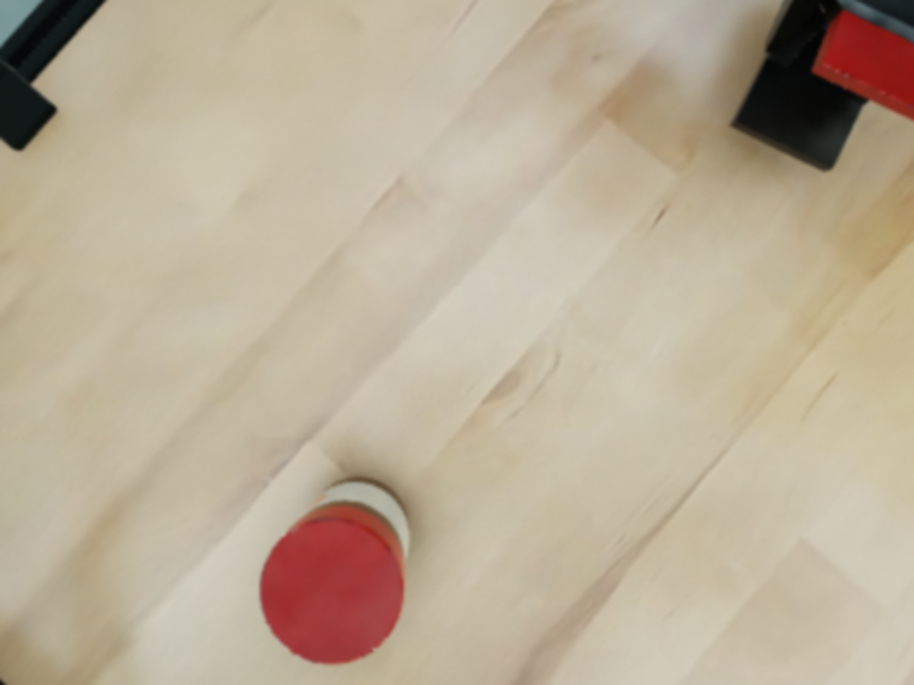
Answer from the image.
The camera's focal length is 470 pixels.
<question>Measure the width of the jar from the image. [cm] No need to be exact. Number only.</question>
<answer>4</answer>
